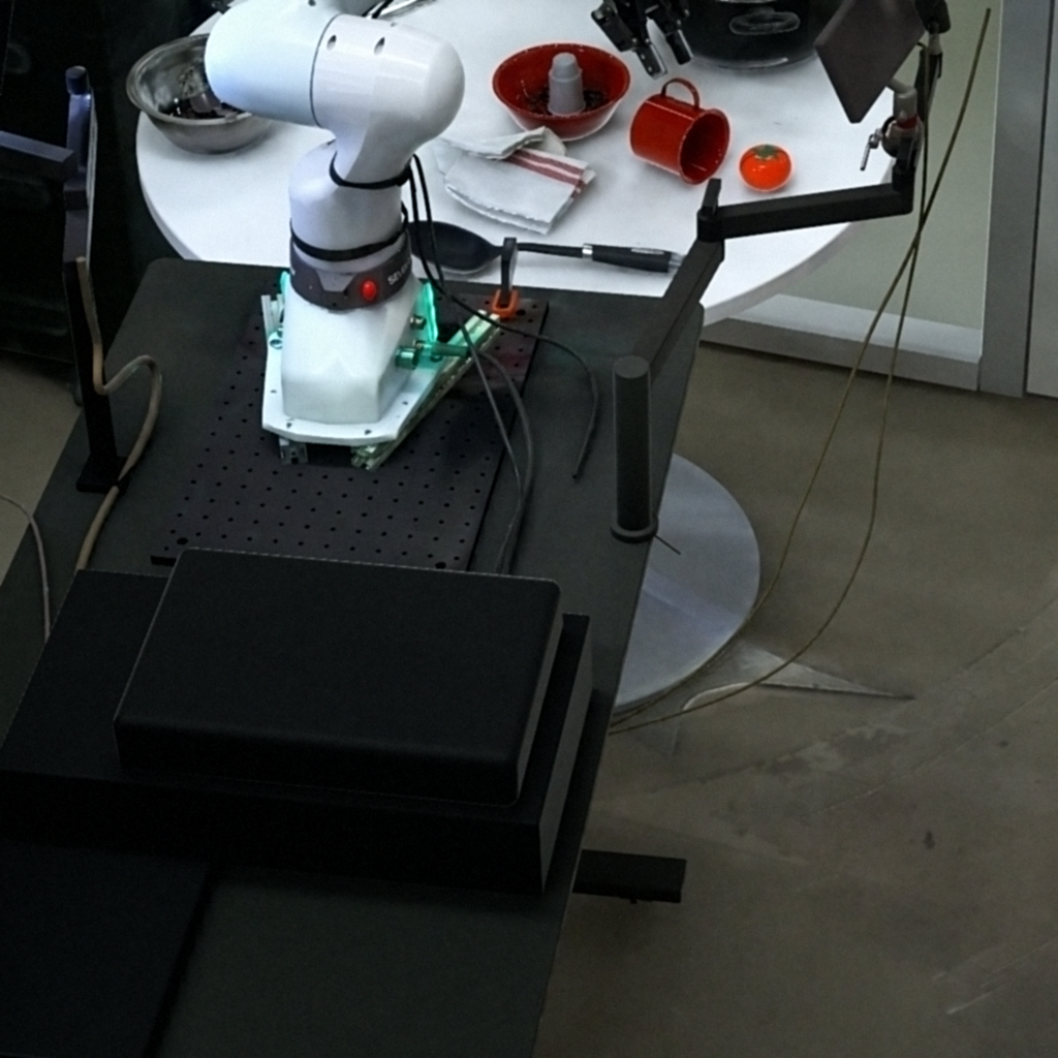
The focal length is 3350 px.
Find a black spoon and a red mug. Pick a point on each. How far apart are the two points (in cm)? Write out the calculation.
Black spoon: at (646, 263), depth ≈ 372.8 cm
Red mug: at (692, 142), depth ≈ 391.4 cm
Difference across the image ≈ 16.9 cm
Depth difference = 391.4 - 372.8 = 18.6 cm
Total distance = √(difference across the image² + depth difference²) = √(16.9² + 18.6²) = 25.1 cm
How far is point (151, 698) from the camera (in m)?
2.85
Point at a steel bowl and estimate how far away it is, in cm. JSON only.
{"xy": [160, 99], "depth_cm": 400.5}
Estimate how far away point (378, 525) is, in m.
3.23
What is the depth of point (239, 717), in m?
2.83
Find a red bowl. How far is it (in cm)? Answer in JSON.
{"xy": [598, 68], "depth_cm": 400.9}
